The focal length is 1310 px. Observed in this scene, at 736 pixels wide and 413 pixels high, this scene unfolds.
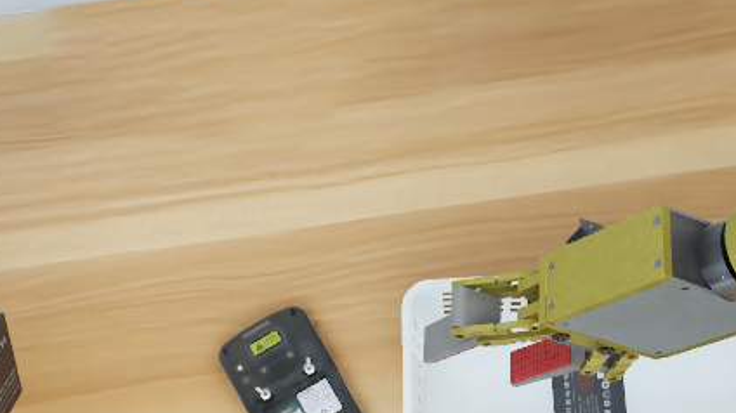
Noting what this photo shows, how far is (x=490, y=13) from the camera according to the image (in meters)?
1.043

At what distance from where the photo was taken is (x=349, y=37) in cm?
104.5

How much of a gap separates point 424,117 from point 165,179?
20.7 centimetres

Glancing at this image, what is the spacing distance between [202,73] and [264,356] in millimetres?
240

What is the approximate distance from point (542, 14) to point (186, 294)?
0.356 meters

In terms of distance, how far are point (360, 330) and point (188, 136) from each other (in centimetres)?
20.7

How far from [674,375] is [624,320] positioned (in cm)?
28.7

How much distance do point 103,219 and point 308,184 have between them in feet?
0.527

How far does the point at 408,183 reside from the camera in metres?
1.009

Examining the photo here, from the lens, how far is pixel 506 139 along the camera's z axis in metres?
1.014

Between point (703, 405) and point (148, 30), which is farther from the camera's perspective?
point (148, 30)

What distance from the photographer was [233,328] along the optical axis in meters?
0.987

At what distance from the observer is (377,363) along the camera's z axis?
3.194 feet

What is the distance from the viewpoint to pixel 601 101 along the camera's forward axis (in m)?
1.018

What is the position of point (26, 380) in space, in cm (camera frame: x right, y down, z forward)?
(-25.6, 13.1, 98.6)

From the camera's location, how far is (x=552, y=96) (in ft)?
3.350

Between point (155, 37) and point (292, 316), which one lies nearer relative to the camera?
point (292, 316)

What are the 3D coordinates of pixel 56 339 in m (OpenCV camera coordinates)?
(-0.236, 0.101, 0.993)

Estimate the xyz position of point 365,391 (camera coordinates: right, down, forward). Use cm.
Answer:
(-0.2, 13.7, 96.8)

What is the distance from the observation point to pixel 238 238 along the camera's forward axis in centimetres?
100.6
